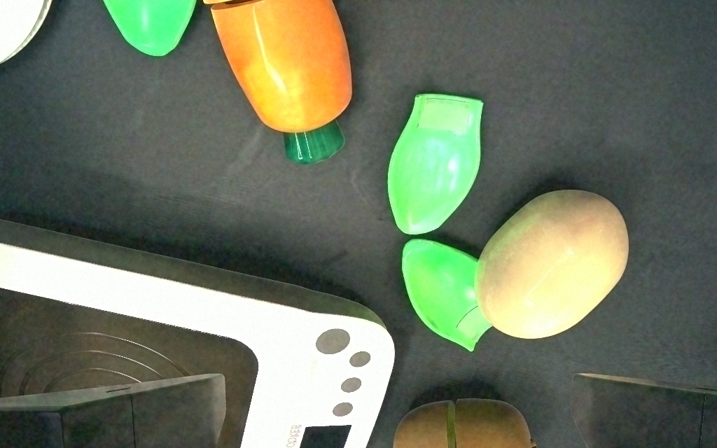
- sideways and up-down TCP shift to the toy carrot seen at (292, 49) (cm): 2.9 to the left / 8.4 up
- finger alignment to the toy egg seen at (540, 261) (cm): 5.1 to the right / 1.6 up
- horizontal and vertical end effector correction for the husk leaf seen at (421, 171) (cm): 1.3 to the right / 4.3 up
- the surface at (14, 284) side-to-side offset from the gripper axis (cm): 13.5 to the left
- the surface at (5, 23) left-right relation to gripper: left
